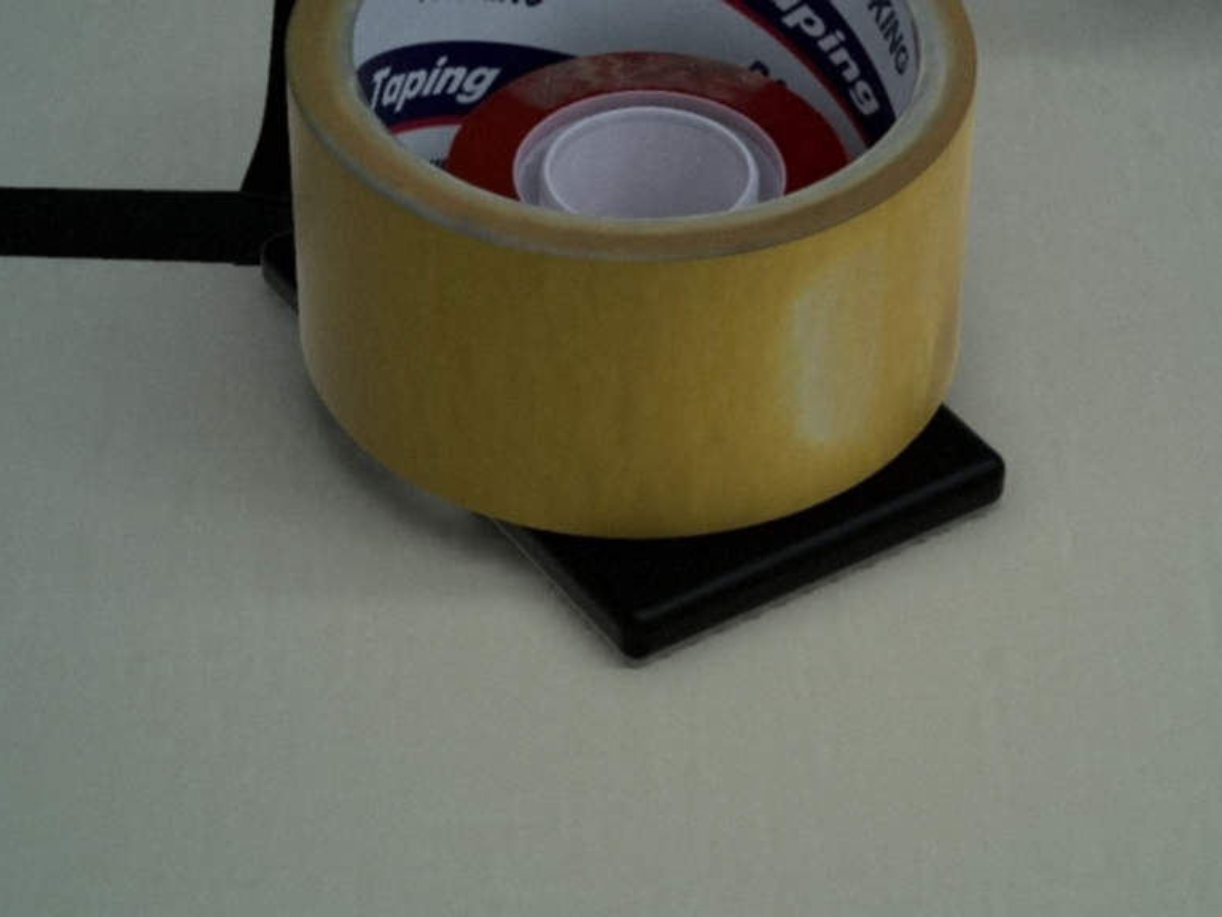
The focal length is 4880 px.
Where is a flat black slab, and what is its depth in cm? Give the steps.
Pixel: (640, 586)
Opposite edges: (561, 590), (1005, 477)
Apparent span = √((1005 − 561)² + (590 − 477)²) = 458 px
True span ≈ 6.3 cm
Depth = focal length × true span / apparent span = 4880 × 6.3 / 458 = 67.1 cm
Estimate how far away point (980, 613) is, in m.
0.645
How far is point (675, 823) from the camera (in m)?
0.614
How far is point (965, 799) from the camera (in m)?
0.618
